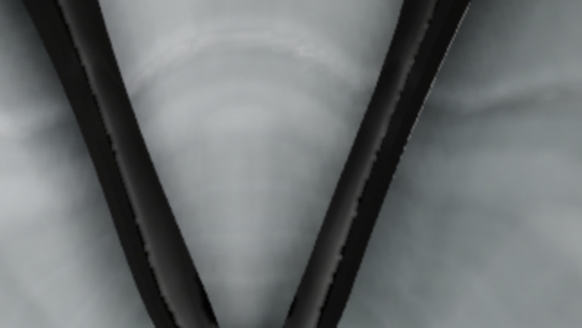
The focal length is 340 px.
| the spot at (51, 292) depth | 5 centimetres |
| the black plastic utensil at (136, 195) distance from viewpoint | 6 centimetres |
| 3D dist the spot at (202, 105) to the black plastic utensil at (136, 195) | 2 centimetres |
| distance camera to the spot at (435, 213) | 7 centimetres |
| camera range to the spot at (244, 235) | 8 centimetres |
